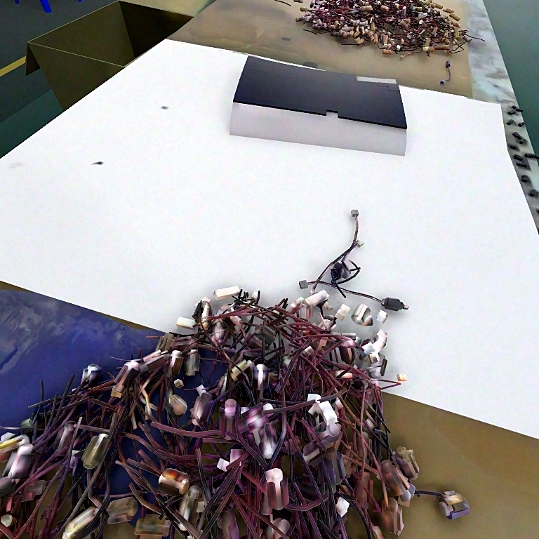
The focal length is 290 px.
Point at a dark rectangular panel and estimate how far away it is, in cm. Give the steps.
Location: (307, 114)
Opposite edges: (234, 94), (404, 115)
Apparent size = sqrt((404 - 234)^2 + (115 - 94)^2) = 171 px
Actual size ≈ 14.7 cm
Depth = focal length * actual size / apparent size = 290 * 14.7 / 171 = 24.9 cm
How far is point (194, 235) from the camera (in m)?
0.185
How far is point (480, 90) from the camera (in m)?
0.321
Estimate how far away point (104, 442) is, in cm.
10.5
